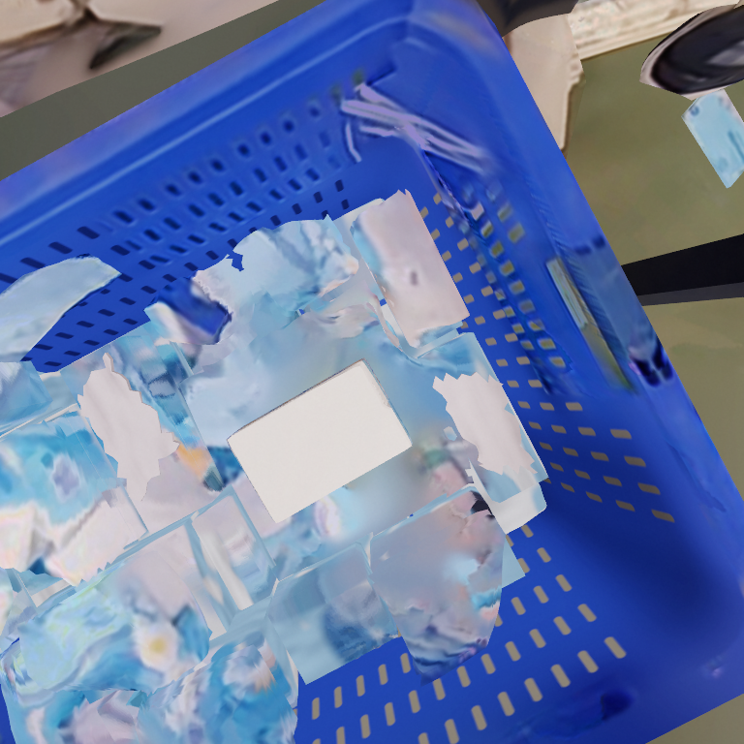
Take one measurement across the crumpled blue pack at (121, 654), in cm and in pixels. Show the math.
True span ≈ 9.9 cm
Edge pixels: (84, 588), (142, 691)
Apparent span = √((142 - 84)² + (691 - 588)²) = 118 px
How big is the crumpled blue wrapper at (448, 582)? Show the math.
True span ≈ 10.4 cm
Edge pixels: (426, 537), (482, 649)
Apparent span = √((482 - 426)² + (649 - 537)²) = 125 px
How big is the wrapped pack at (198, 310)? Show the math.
True span ≈ 9.7 cm
Edge pixels: (159, 334), (245, 283)
Apparent span = √((245 - 159)² + (334 - 283)²) = 100 px
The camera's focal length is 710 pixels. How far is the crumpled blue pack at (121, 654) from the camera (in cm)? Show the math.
Distance from the camera = focal length · true span / apparent span = 710 · 9.9 / 118 = 59.6 cm
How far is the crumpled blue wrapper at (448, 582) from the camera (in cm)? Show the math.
Distance from the camera = focal length · true span / apparent span = 710 · 10.4 / 125 = 59.1 cm
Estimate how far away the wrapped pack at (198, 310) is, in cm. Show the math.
Distance from the camera = focal length · true span / apparent span = 710 · 9.7 / 100 = 68.9 cm
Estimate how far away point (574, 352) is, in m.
0.528
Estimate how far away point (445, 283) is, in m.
0.615
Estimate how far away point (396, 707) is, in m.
0.597
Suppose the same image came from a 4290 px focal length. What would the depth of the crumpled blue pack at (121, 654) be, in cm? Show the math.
Distance from the camera = focal length · true span / apparent span = 4290 · 9.9 / 118 = 359.9 cm
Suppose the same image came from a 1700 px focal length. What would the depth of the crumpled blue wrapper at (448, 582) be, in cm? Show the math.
Distance from the camera = focal length · true span / apparent span = 1700 · 10.4 / 125 = 141.4 cm
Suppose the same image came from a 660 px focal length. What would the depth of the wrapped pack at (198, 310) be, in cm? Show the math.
Distance from the camera = focal length · true span / apparent span = 660 · 9.7 / 100 = 64.0 cm
